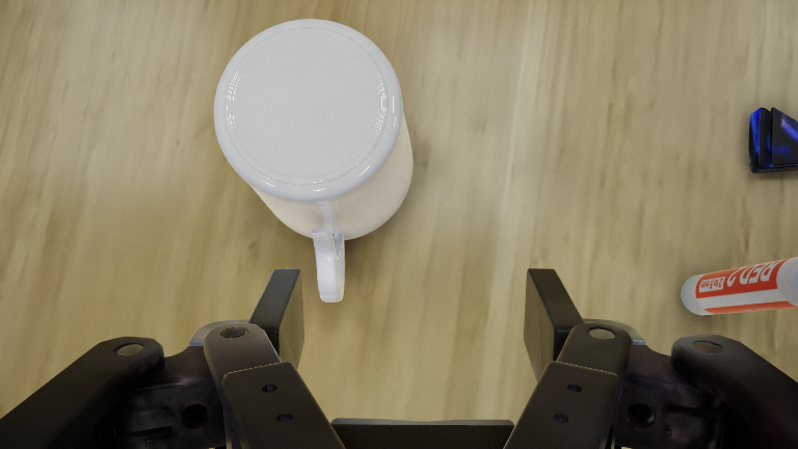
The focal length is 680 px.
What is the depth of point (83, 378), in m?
0.117
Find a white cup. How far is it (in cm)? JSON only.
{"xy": [350, 177], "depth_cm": 22.9}
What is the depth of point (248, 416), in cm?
9.8
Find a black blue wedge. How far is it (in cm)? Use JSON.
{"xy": [778, 140], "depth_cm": 30.0}
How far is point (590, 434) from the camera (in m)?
0.094
